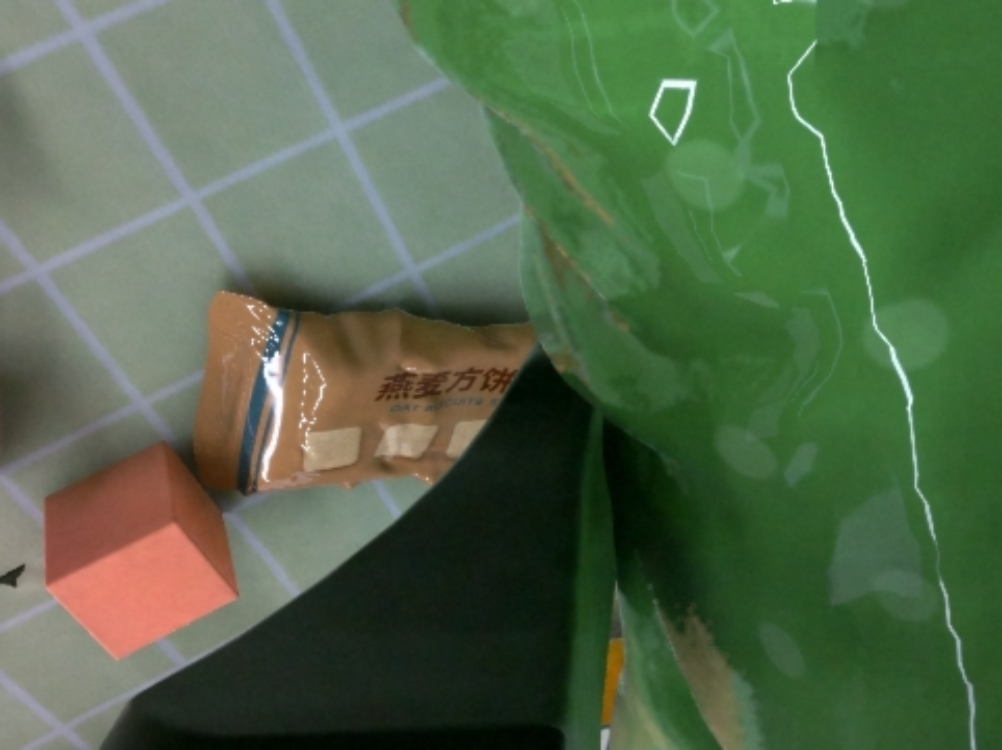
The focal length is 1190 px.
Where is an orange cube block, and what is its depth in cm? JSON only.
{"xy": [117, 570], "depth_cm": 29.9}
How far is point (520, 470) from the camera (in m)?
0.09
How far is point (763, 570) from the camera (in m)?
0.07
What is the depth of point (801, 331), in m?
0.06
